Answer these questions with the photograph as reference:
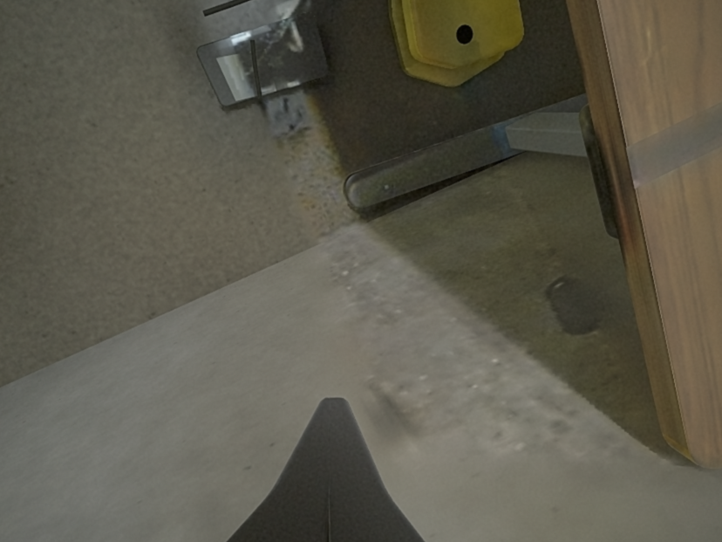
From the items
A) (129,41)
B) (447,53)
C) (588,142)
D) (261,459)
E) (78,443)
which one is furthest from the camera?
(447,53)

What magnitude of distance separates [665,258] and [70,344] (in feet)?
3.49

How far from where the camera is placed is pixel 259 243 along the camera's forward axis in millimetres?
1142

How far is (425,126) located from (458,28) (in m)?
0.19

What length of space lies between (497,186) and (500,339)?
54.8 centimetres

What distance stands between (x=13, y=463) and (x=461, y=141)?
94.9cm

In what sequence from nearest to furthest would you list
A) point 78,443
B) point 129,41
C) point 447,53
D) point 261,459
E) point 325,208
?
point 261,459 → point 78,443 → point 129,41 → point 447,53 → point 325,208

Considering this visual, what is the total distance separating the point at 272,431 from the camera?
2.027 ft

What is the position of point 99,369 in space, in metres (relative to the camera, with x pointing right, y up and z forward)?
(-0.449, -0.169, 0.970)

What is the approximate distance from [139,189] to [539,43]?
2.802ft

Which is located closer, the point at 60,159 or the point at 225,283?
the point at 60,159

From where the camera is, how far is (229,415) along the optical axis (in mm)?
681

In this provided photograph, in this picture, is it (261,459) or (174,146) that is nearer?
(261,459)

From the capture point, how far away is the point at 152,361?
91.9 cm

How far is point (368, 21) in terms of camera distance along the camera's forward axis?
1091 millimetres

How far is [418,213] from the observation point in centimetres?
112.9

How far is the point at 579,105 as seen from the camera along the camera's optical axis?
122.9 cm

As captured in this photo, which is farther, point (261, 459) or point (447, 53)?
point (447, 53)

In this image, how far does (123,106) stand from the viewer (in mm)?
1008

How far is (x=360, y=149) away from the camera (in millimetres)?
1151

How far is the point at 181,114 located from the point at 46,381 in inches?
21.21

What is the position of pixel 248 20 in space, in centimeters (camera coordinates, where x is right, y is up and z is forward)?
(-20.4, 45.1, 103.0)

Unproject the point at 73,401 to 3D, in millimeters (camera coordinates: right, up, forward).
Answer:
(-450, -205, 883)
